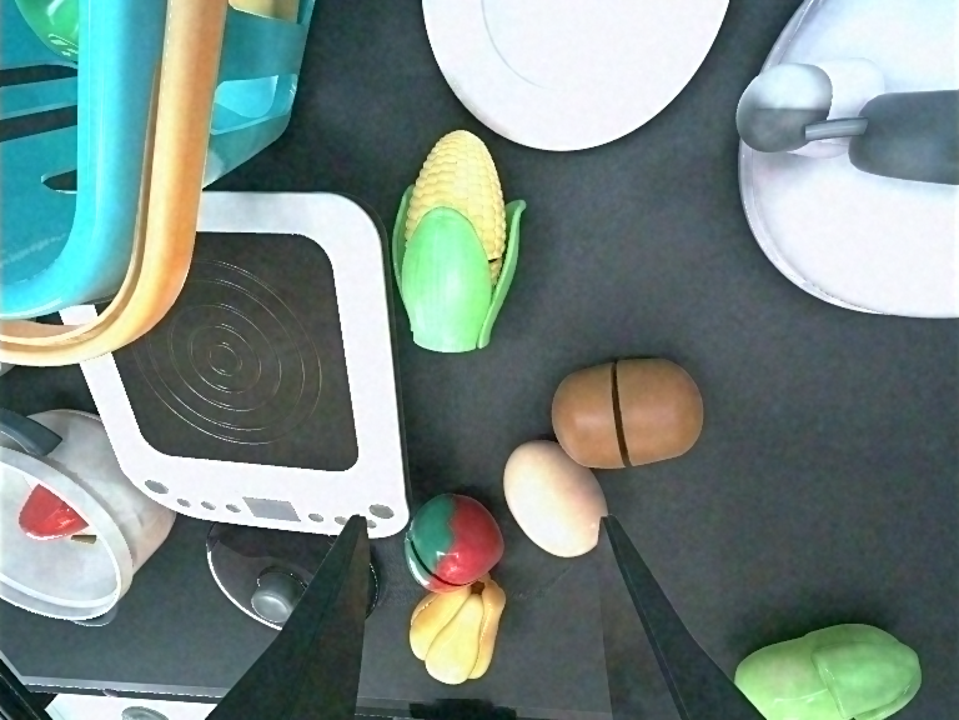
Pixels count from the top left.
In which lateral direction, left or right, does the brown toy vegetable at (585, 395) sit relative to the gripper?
right
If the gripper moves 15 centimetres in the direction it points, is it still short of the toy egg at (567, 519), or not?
no
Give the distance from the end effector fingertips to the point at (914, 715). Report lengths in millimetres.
362 millimetres
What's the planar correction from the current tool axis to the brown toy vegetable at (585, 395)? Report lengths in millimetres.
right: 41 millimetres, down: 18 millimetres
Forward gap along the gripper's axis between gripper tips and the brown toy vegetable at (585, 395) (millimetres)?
98 millimetres
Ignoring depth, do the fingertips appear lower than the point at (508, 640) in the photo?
no
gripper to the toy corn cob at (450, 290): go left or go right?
left
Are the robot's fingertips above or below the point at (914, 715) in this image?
above
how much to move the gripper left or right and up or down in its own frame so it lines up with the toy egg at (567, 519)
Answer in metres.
right: 0.037 metres, down: 0.075 metres
